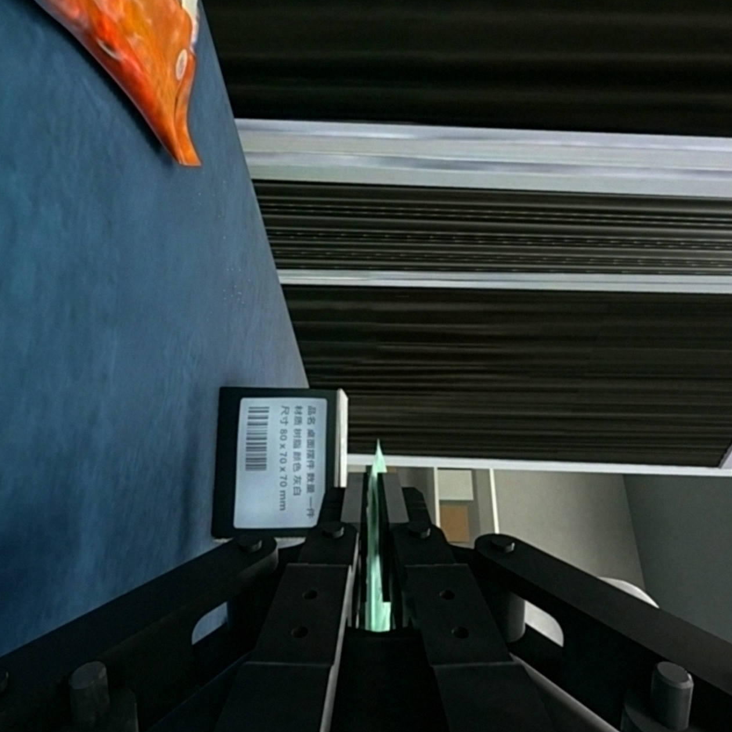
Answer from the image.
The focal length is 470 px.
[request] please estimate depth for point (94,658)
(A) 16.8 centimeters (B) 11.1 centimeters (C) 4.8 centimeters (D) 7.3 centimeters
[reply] (D)
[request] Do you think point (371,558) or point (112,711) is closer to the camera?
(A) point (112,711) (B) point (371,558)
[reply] (A)
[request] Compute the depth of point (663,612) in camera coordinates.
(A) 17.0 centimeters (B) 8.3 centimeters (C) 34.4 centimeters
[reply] (B)
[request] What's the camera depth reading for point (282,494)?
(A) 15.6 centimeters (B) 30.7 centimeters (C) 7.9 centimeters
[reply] (B)
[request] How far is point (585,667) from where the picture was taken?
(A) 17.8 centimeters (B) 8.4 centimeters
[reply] (B)
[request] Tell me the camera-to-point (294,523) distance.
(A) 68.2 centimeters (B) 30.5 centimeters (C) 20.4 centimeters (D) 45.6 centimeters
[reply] (B)
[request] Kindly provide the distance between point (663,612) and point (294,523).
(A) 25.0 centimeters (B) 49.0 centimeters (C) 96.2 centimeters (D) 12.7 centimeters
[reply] (A)
